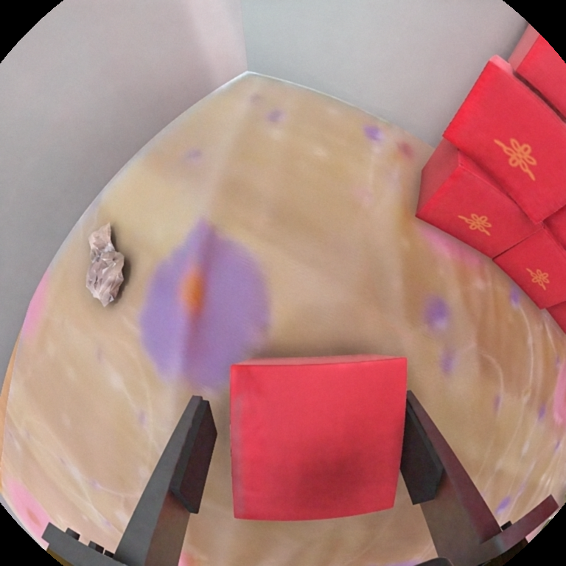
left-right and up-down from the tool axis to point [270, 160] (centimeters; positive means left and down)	[1.8, -11.6]
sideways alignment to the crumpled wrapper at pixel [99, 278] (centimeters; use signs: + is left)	12.1
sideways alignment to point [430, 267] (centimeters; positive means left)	-8.6
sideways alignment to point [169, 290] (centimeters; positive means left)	7.6
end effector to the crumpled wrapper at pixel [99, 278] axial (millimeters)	48
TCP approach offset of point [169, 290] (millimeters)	58
